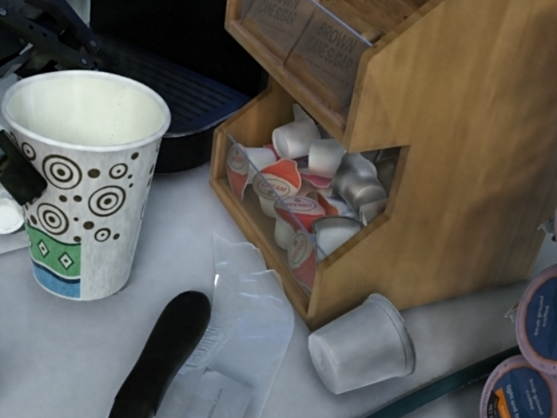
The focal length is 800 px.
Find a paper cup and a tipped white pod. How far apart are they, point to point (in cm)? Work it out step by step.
Paper cup: pixel (60, 115), depth ≈ 47.0 cm
Tipped white pod: pixel (388, 344), depth ≈ 43.6 cm
Difference in the image plane ≈ 22.6 cm
Depth difference = 47.0 − 43.6 = 3.4 cm
Distance = √(difference in the image plane² + depth difference²) = √(22.6² + 3.4²) = 22.9 cm
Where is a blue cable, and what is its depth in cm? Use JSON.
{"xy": [438, 388], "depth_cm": 45.2}
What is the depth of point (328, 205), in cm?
53.9
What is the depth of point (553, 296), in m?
0.357
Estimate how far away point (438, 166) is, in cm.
45.8
